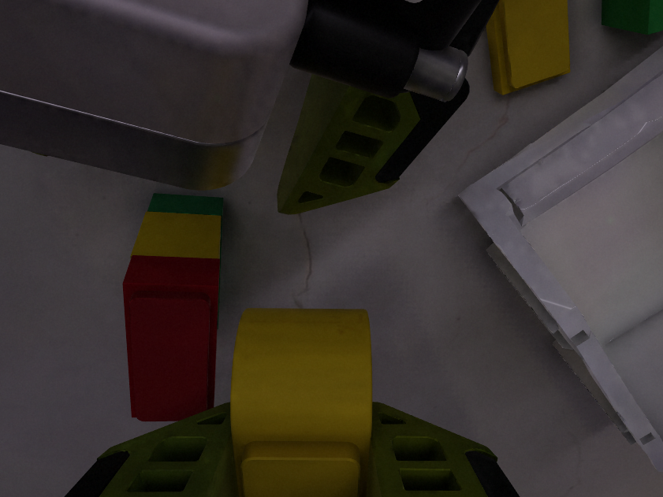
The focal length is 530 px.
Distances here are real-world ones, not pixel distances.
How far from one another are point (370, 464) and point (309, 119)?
92 mm

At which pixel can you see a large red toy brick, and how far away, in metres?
(173,318), 0.183 metres

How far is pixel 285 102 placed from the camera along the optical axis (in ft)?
0.768

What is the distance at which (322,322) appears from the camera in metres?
0.127

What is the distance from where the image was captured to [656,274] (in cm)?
31.2

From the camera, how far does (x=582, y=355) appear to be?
224 mm

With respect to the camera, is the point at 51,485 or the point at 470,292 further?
the point at 51,485

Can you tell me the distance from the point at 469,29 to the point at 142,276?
0.437 ft

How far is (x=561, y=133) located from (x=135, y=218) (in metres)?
0.195

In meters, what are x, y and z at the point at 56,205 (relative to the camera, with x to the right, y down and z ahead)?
(-0.125, -0.019, 0.241)

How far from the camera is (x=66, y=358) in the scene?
11.13 inches

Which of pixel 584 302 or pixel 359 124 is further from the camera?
pixel 584 302

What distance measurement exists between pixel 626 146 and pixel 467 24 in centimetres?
14.9

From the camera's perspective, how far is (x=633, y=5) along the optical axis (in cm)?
21.4

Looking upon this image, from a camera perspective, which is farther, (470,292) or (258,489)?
(470,292)

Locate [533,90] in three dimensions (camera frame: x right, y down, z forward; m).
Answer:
(0.094, -0.074, 0.248)

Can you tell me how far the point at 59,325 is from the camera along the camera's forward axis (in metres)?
0.272

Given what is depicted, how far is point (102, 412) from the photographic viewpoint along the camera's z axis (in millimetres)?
305
